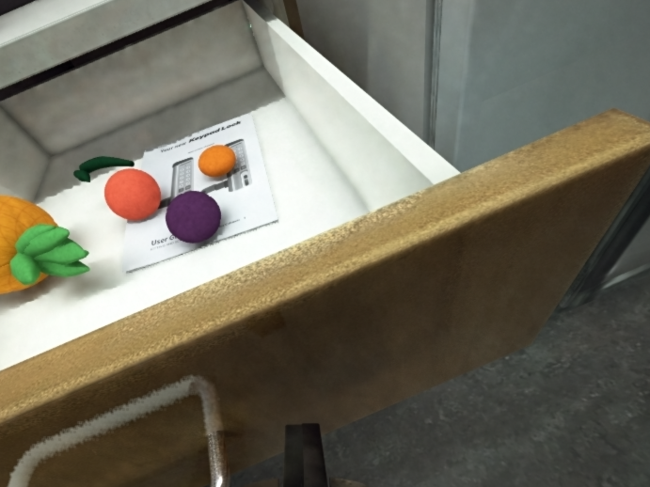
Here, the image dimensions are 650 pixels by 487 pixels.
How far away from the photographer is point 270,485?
8.4 cm

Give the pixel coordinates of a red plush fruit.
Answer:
(129, 201)

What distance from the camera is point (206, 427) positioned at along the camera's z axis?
0.14 metres

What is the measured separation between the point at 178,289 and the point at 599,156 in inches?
10.54

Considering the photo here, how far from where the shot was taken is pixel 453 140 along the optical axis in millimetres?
358

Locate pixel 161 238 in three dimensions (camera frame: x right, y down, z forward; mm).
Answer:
(-159, -5, 308)

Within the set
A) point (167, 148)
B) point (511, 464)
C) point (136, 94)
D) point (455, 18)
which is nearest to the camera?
point (455, 18)

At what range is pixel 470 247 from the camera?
0.11 metres

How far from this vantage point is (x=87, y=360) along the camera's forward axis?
0.09 m

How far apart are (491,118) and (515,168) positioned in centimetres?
28.2

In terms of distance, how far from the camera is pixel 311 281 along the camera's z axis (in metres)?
0.10

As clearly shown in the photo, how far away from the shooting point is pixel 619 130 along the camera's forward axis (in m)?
0.11

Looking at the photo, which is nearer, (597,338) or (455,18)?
(455,18)

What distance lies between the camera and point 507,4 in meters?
0.28

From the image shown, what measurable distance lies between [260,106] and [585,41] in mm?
343

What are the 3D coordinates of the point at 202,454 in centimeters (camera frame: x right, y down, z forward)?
(-6.1, 10.4, 15.6)

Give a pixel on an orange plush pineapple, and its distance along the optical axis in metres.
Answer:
[22, 257], 0.248 metres

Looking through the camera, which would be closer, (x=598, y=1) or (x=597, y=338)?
(x=598, y=1)

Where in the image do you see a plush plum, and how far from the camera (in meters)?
[192, 226], 0.275 meters

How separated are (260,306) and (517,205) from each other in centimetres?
8.0
